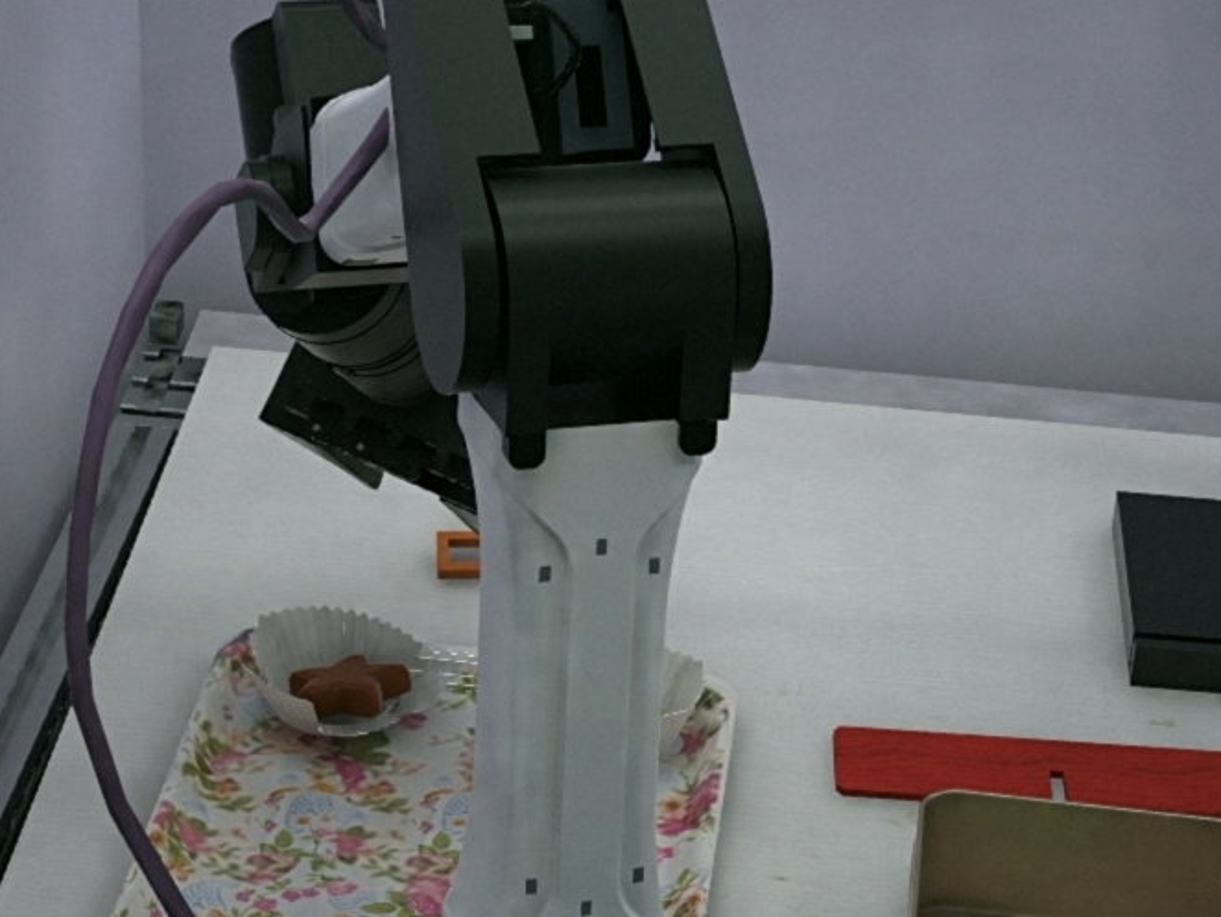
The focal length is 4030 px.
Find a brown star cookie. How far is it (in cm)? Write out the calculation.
Position in the image: (351, 678)
Opposite edges: (289, 687), (410, 683)
Size in pixels = √((410 - 289)² + (687 - 683)²) = 121 px
Real size ≈ 5.0 cm
Depth = focal length × real size / size in pixels = 4030 × 5.0 / 121 = 166.5 cm
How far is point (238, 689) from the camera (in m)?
1.646
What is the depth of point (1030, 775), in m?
1.638
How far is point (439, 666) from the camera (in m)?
1.671
